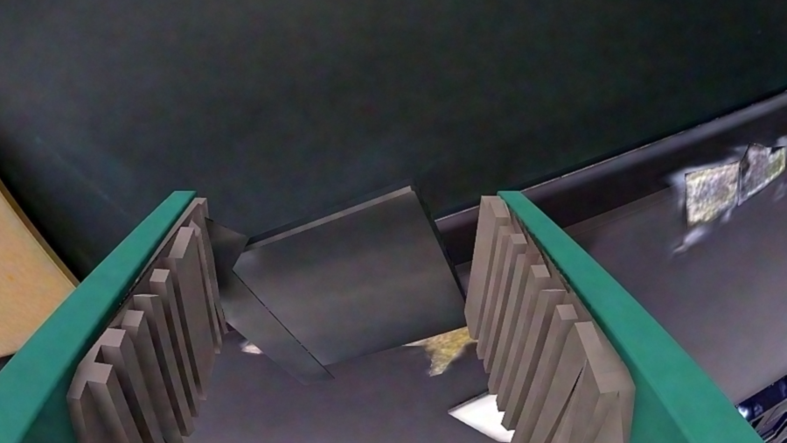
What's the left-right and up-down distance between where the gripper is pointing and the small mottled scrap @ (766,161)? Measure in cm.
12.4 centimeters to the right / 1.4 centimeters up
How far must the end effector move forward until its tips are level with the small mottled scrap @ (766,161)? Measure in cm.
approximately 2.2 centimeters
